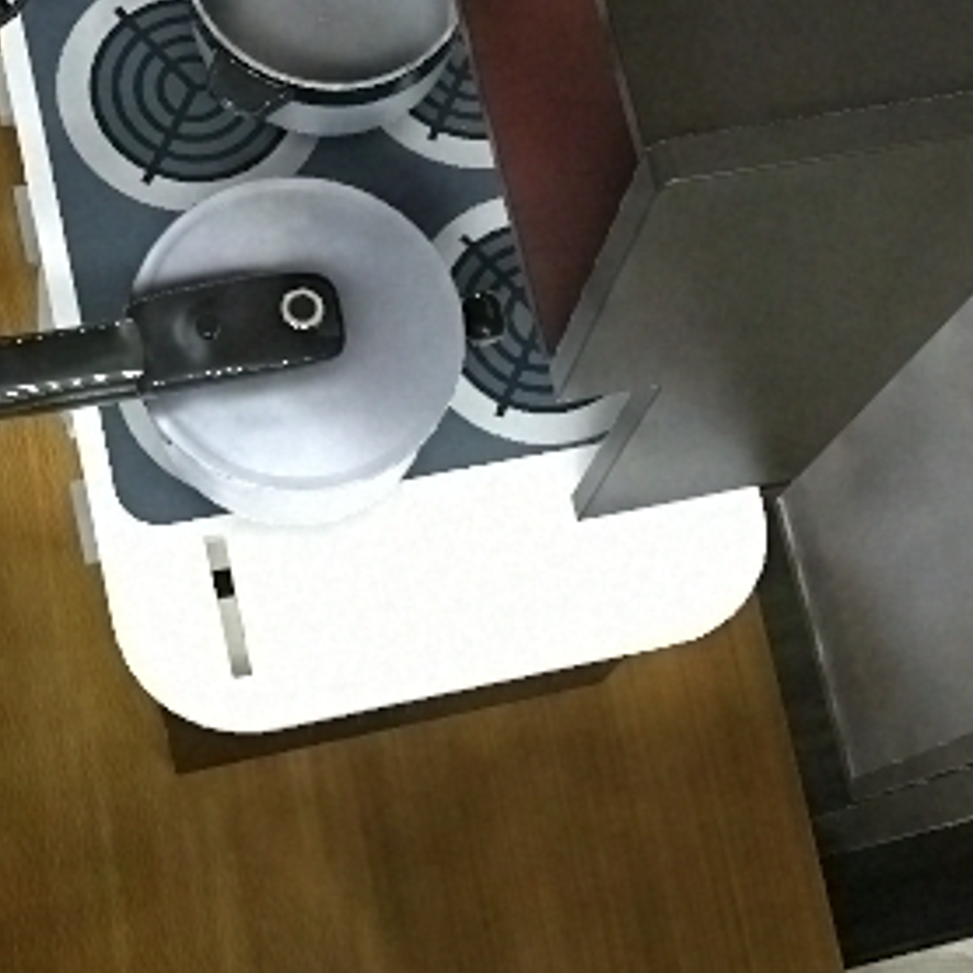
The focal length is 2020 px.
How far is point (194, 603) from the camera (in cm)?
83.8
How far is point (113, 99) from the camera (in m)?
0.888
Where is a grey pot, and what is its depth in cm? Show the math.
Position in the image: (274, 348)
Endpoints: (180, 472), (287, 175)
Apparent size = √((287 - 180)² + (472 - 175)²) = 316 px
Actual size ≈ 12.7 cm
Distance from the camera = focal length · actual size / apparent size = 2020 · 12.7 / 316 = 81.2 cm
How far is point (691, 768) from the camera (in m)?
1.387
